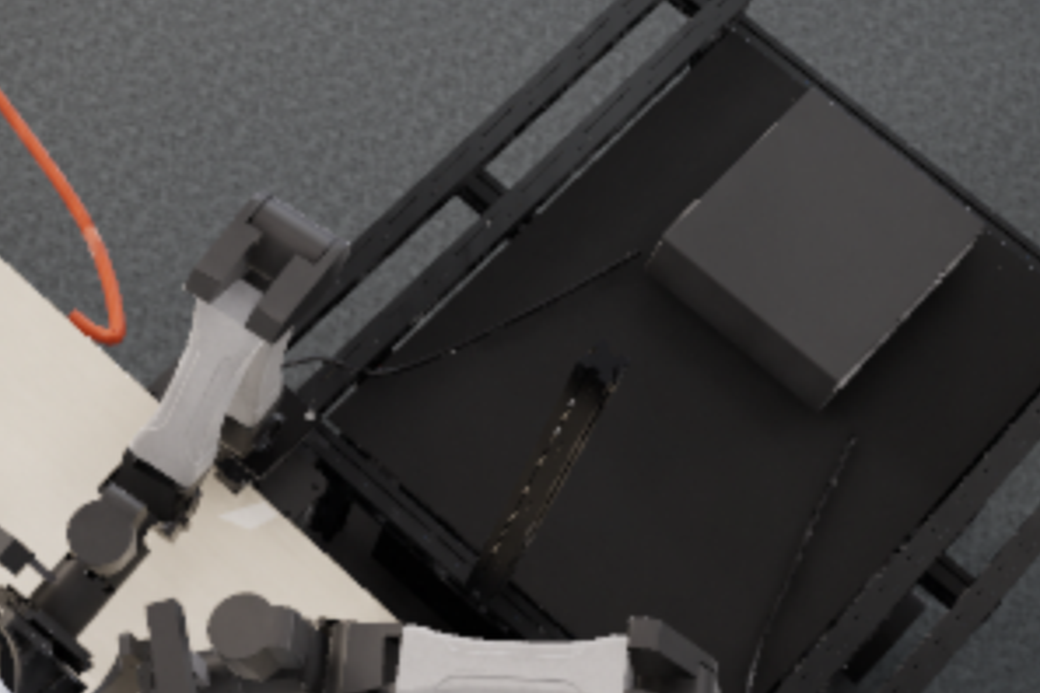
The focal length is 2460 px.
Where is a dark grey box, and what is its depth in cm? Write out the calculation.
Pixel: (814, 215)
Edge pixels: (729, 339), (895, 154)
Apparent span = √((895 - 729)² + (339 - 154)²) = 249 px
True span ≈ 26.9 cm
Distance from the camera = focal length × true span / apparent span = 2460 × 26.9 / 249 = 265.8 cm
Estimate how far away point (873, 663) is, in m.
3.087
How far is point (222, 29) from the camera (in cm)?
351.6
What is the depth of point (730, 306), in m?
2.477
